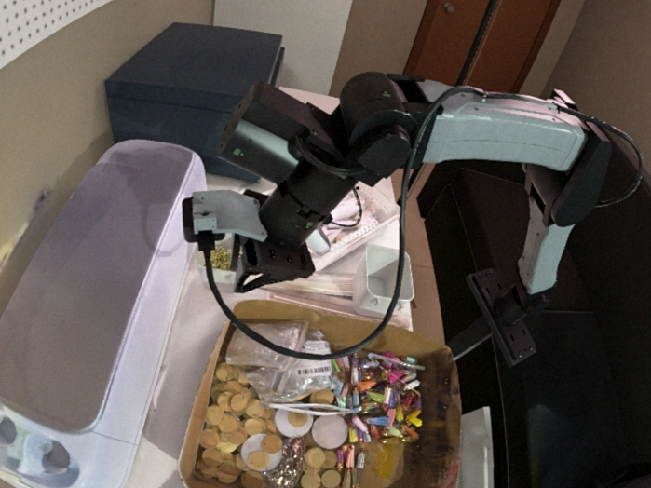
How far does the camera sit from the brown cardboard box near [387, 477]? Roughly 415mm.
quick check: the white disc near [332, 427] or the point at [586, 117] closer to cam? The point at [586, 117].
whats closer to the camera the white cutting machine near [69, 329] or the point at [507, 247] It's the white cutting machine near [69, 329].
Give me the direct distance from the point at [82, 230] to the white disc near [332, 427]. About 427mm, straight-line.
Depth check: which is nearer the camera, the point at [62, 442] or the point at [82, 230]? Pretty sure it's the point at [62, 442].
Checking: how far is the point at [249, 39] from my camera right now? Close to 728mm.
Please tell me the depth of the point at [317, 388] as seen from the camera. 455mm.
camera to the point at [397, 254] distance pls The point at [397, 254] sits about 571mm away.
